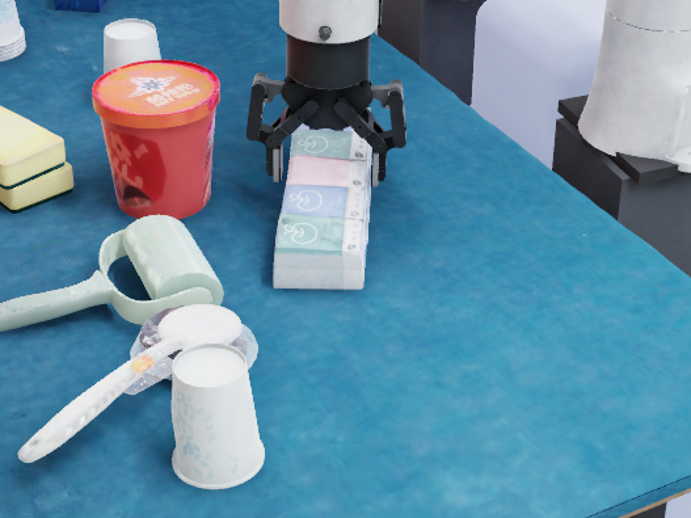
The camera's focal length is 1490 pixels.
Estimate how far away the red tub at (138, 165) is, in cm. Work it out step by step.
True span ≈ 9.4 cm
Edges: (111, 169), (212, 162)
Span in the image = sqrt((212 - 111)^2 + (169 - 162)^2) = 101 px
Depth = focal length * true span / span in the image = 1490 * 9.4 / 101 = 138.7 cm
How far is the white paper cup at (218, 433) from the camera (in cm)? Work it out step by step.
True span ≈ 10.6 cm
Edges: (218, 343), (218, 488)
Span in the image = 488 - 343 = 145 px
Depth = focal length * true span / span in the image = 1490 * 10.6 / 145 = 108.9 cm
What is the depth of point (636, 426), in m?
1.17
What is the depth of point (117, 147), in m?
1.37
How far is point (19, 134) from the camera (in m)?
1.43
